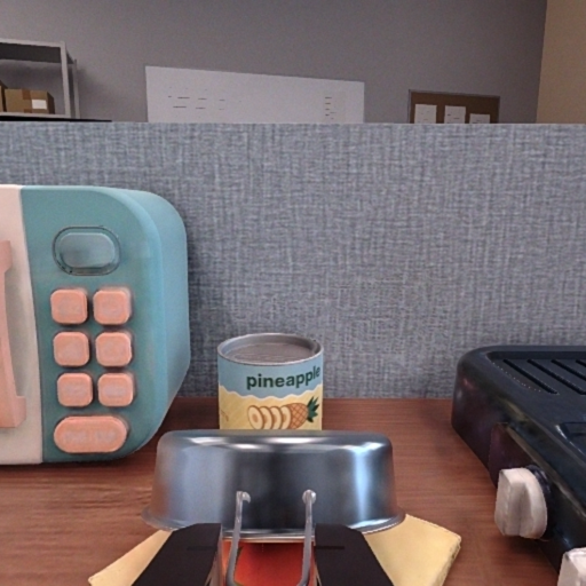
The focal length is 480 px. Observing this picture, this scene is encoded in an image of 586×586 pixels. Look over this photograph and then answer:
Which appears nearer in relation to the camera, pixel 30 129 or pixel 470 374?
pixel 470 374

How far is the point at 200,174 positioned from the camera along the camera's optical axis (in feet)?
1.119

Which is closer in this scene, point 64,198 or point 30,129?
point 64,198

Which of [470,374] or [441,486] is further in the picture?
[470,374]

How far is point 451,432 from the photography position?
1.009 feet

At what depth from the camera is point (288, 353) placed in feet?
1.016

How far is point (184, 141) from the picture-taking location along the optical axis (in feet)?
1.106

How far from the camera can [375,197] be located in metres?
0.343

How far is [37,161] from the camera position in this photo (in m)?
0.340

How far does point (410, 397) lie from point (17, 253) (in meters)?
0.283

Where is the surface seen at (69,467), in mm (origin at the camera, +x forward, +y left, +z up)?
(264, 124, -97)

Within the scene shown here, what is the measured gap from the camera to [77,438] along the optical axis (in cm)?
25.6

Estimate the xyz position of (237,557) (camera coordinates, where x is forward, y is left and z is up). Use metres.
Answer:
(0.165, 0.019, -0.092)

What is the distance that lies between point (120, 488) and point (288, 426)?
9.4 cm

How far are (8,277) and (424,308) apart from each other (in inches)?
10.62

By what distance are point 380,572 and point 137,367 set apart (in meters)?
0.190

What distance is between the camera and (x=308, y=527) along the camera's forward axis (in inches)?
5.32
